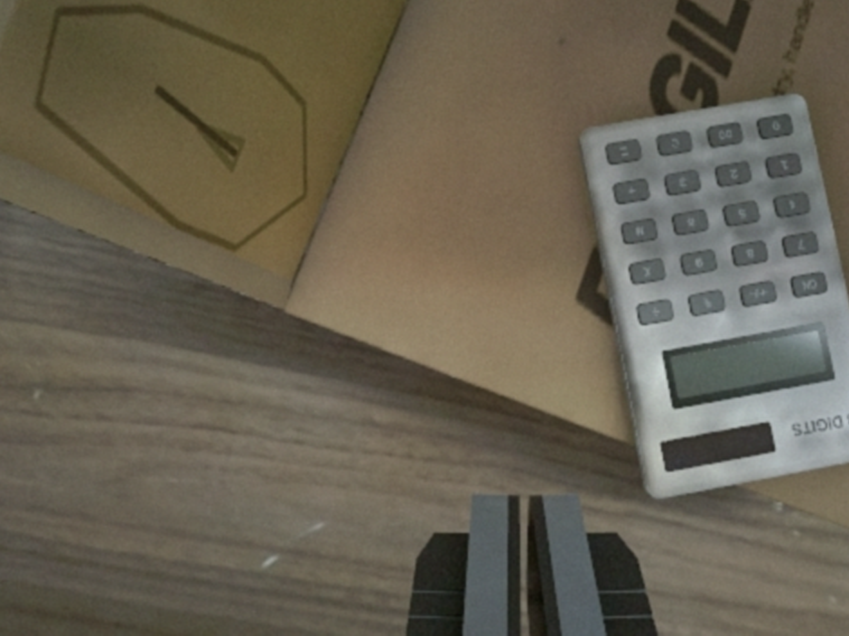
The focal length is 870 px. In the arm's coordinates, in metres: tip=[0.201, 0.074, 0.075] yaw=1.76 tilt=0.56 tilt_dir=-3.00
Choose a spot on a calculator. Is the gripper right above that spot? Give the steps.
Calculator: at (750, 333)
Going straight down, the gripper lands at: (488, 462)
Offset right in the image: about 0.057 m
Offset up in the image: about 0.038 m
Image right, in the arm's axes = (cos(yaw), sin(yaw)) = (cos(1.76), sin(1.76)) = (-0.188, 0.982)
Image up, in the arm's axes = (-sin(yaw), cos(yaw)) = (-0.982, -0.188)
Move = offset right * image right + offset up * image up = 0.057 * (-0.188, 0.982) + 0.038 * (-0.982, -0.188) = (-0.048, 0.049) m
Target = tip + move = (0.201, 0.074) + (-0.048, 0.049) = (0.153, 0.123) m
Length of the move = sqrt((-0.048)^2 + 0.049^2) = 0.069 m
Lined up (within 0.02 m)? 0.069 >= 0.02, so no
